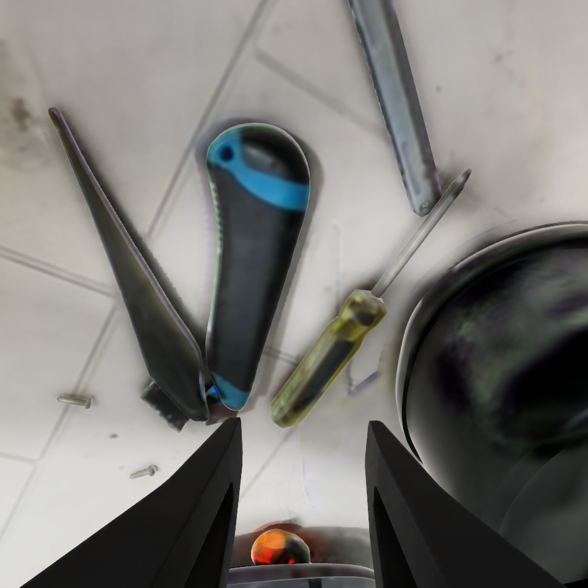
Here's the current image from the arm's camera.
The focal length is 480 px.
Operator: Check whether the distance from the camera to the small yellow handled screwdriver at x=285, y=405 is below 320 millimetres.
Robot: Yes.
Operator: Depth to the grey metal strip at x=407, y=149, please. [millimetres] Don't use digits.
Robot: Two hundred two millimetres.
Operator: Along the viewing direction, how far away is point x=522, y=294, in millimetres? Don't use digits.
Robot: One hundred ninety-nine millimetres.
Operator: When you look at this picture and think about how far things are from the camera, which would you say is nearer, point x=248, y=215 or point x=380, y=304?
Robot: Point x=248, y=215.
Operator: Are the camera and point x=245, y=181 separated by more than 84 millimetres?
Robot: Yes.
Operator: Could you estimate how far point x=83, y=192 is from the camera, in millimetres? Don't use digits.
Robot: One hundred eighty-six millimetres.
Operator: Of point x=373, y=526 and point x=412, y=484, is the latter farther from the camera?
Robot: No.
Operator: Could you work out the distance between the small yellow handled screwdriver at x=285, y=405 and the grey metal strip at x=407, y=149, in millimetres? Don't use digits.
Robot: One hundred thirty-nine millimetres.
